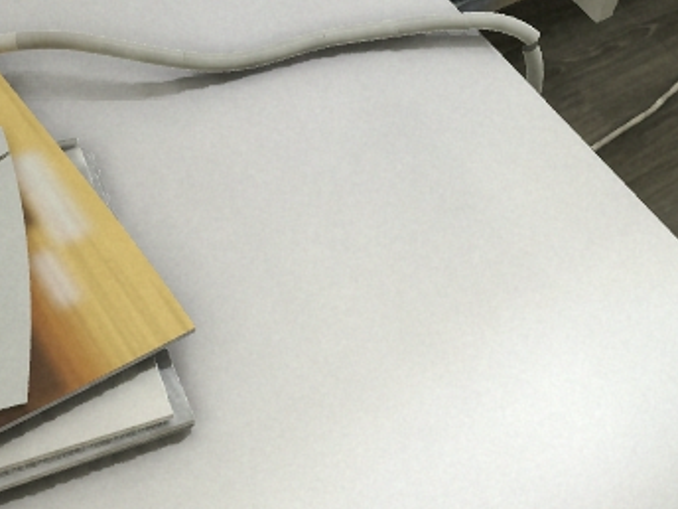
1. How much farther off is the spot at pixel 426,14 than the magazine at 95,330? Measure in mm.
approx. 170 millimeters
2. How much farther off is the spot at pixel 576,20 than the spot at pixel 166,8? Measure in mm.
approx. 1293 millimeters
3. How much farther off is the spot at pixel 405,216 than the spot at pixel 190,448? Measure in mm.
approx. 84 millimeters
